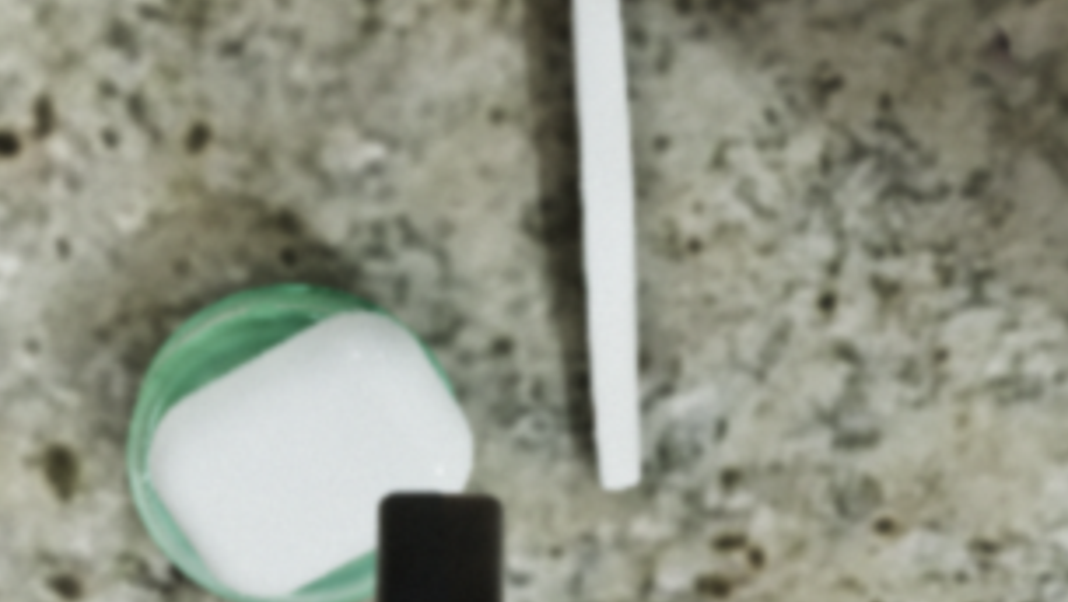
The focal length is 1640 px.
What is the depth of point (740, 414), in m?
0.35
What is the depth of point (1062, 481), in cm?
35.2
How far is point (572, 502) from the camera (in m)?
0.35
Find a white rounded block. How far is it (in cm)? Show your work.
Location: (236, 449)
Edge pixels: (179, 528), (441, 381)
Size in the image = √((441 - 179)² + (528 - 381)²) = 300 px
True size ≈ 5.8 cm
Depth = focal length × true size / size in the image = 1640 × 5.8 / 300 = 31.7 cm
